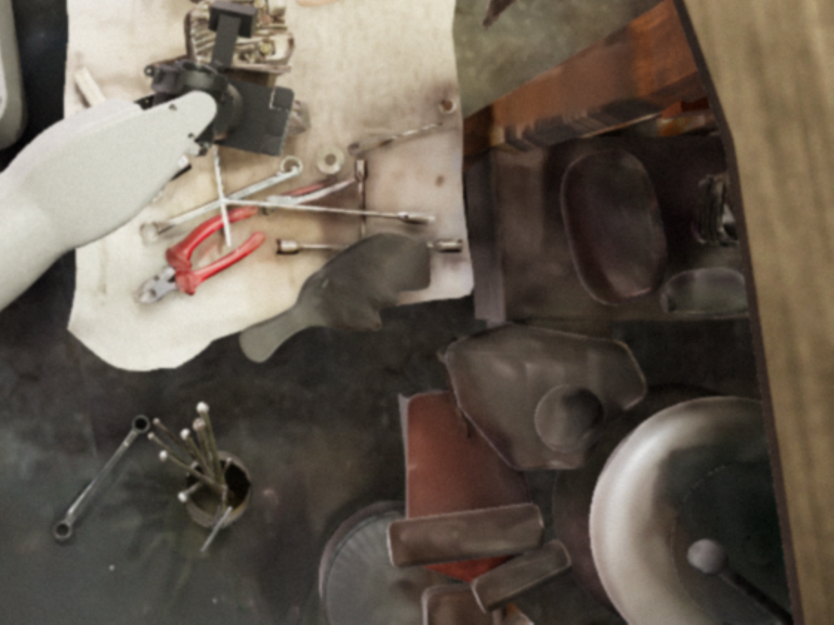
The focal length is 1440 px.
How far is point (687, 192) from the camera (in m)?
1.926
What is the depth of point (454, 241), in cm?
180.5
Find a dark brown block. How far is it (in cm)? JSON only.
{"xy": [475, 600], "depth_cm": 194.2}
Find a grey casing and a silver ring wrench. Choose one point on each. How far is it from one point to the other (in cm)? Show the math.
Grey casing: pixel (572, 376), depth ≈ 189.2 cm
Silver ring wrench: pixel (205, 208), depth ≈ 178.0 cm
Gap in the image plane ≈ 51.5 cm
Depth gap = 189.2 − 178.0 = 11.2 cm
Distance = √(gap in the image plane² + depth gap²) = √(51.5² + 11.2²) = 52.7 cm
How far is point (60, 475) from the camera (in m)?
2.087
